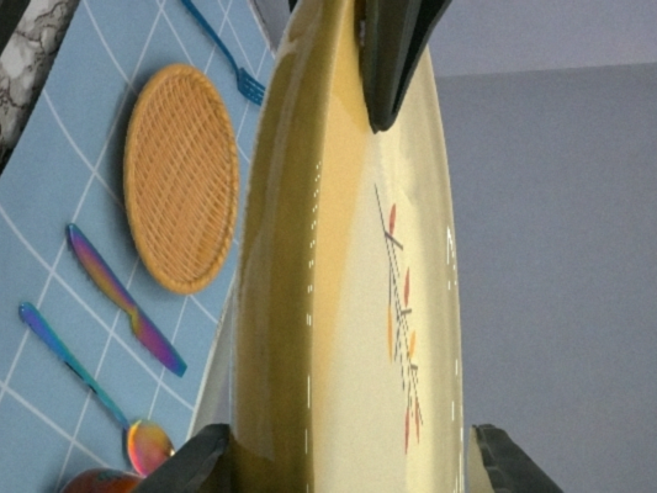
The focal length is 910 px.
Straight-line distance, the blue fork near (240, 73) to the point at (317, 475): 73.5 cm.
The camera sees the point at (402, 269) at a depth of 26.0 cm.
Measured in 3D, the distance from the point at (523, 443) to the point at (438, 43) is 43.8 cm.
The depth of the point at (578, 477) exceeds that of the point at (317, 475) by 54.8 cm.
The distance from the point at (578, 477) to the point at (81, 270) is 40.6 cm.
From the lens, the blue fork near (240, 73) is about 85.9 cm away.
